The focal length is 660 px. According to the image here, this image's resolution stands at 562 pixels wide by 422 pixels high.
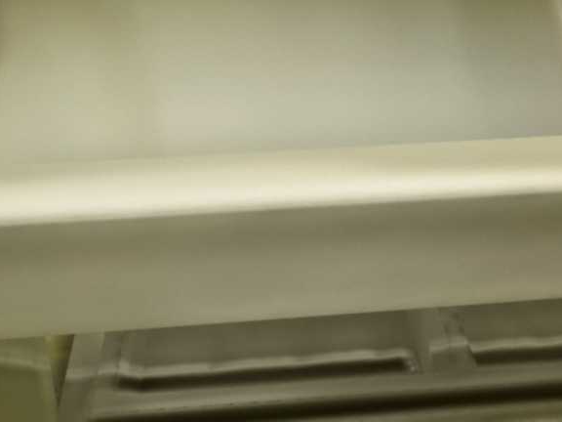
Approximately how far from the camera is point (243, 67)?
0.434ft

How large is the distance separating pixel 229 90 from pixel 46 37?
39mm

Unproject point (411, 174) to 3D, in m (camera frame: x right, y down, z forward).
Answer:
(0.015, -0.004, 0.075)

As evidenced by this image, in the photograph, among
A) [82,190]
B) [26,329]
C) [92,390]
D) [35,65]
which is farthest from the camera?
[92,390]

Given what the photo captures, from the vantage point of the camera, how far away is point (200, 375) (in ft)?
0.948

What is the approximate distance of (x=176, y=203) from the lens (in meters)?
0.073

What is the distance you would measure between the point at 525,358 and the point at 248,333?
12.5 cm

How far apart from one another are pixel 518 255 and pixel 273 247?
3.7cm

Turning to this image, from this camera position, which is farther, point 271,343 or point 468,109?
point 271,343

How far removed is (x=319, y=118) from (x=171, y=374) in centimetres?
19.3

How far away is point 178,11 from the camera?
0.451 ft

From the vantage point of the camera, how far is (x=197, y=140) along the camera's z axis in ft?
0.411

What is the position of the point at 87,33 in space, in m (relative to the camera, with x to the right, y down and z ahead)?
(-0.039, -0.036, 0.134)

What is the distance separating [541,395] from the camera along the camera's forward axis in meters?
0.237

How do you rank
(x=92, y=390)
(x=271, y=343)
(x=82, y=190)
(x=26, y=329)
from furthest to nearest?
1. (x=271, y=343)
2. (x=92, y=390)
3. (x=26, y=329)
4. (x=82, y=190)

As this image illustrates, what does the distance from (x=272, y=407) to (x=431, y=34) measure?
144 mm

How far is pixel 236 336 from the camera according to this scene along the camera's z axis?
30.6 centimetres

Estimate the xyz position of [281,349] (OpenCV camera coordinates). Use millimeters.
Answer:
(0, 63, 299)

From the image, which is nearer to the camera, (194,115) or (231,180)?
(231,180)

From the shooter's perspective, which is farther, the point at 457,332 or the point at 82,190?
the point at 457,332

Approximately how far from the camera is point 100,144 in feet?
0.408

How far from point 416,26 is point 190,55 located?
1.86 inches

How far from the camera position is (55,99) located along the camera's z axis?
0.128 meters
